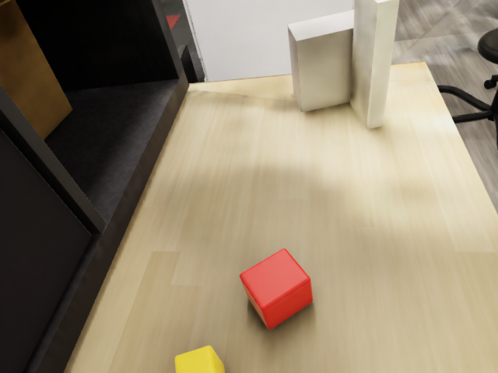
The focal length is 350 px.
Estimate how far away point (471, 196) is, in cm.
40.4
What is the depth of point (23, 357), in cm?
29.9
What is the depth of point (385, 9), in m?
0.398
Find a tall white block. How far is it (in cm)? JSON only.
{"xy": [369, 33], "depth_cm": 43.4}
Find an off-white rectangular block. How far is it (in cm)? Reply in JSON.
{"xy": [315, 75], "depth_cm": 53.3}
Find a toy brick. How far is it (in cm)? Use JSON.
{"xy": [284, 285], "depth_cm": 31.6}
